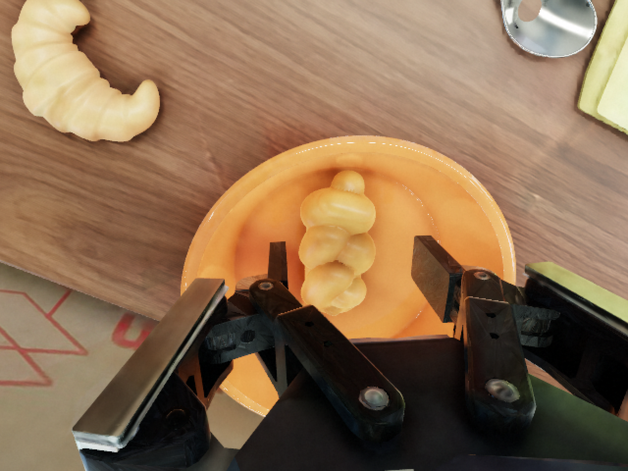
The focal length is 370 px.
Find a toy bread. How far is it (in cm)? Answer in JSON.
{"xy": [344, 212], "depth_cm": 17.7}
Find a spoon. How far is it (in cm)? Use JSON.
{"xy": [562, 31], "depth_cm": 17.5}
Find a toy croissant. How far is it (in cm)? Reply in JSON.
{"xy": [91, 108], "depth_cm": 16.1}
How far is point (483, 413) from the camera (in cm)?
7.1
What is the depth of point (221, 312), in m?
0.112
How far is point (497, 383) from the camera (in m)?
0.074
